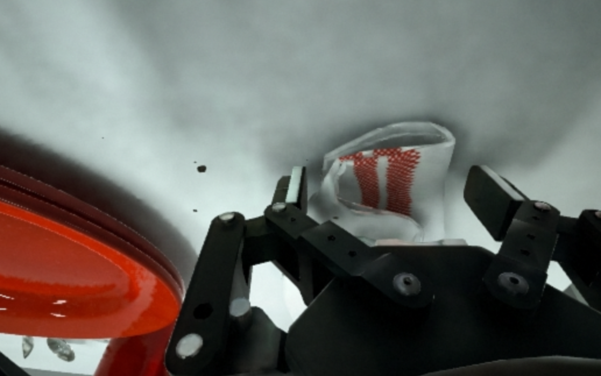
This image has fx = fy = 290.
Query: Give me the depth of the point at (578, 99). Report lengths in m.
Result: 0.120 m.
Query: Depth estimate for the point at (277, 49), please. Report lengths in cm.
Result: 11.6 cm.
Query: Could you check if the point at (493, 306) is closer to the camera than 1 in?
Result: No.
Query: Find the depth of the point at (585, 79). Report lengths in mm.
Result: 113 mm.
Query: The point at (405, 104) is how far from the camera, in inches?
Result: 5.1 in.
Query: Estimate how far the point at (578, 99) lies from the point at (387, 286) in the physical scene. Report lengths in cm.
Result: 13.3 cm.
